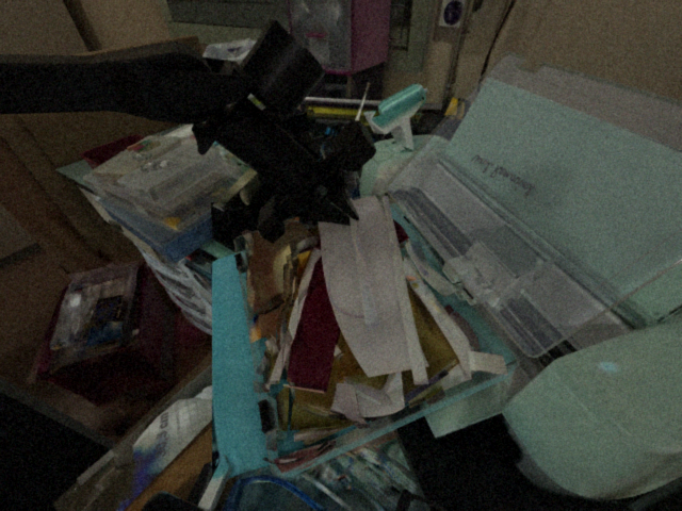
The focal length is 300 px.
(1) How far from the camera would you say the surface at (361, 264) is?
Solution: 14.6 inches
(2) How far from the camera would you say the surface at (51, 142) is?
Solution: 33.7 inches
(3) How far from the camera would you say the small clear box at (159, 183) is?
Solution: 20.1 inches
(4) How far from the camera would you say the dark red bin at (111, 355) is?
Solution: 35.2 inches
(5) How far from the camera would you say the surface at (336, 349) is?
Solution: 13.4 inches
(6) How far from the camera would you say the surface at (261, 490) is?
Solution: 13.0 inches
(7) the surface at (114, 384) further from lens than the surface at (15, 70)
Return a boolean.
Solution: true
